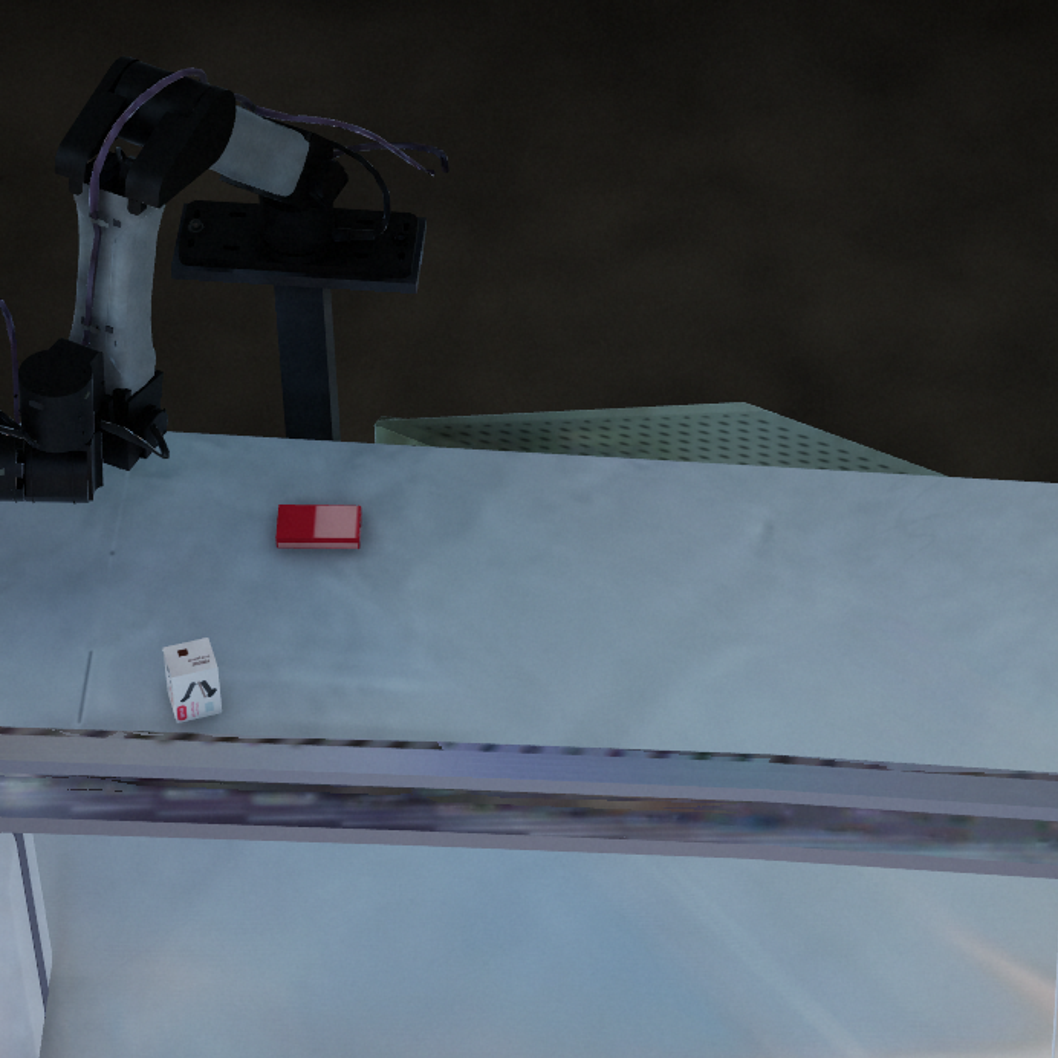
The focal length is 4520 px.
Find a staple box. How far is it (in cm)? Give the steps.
Location: (340, 531)
Edges: (277, 526), (359, 526)
Span in the image = 359 - 277 = 82 px
True span ~ 6.6 cm
Distance = focal length * true span / span in the image = 4520 * 6.6 / 82 = 363.8 cm
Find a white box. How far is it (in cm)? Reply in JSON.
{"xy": [197, 668], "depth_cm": 350.5}
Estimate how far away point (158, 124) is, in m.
3.471
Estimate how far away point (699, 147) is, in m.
4.838
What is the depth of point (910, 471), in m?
3.839
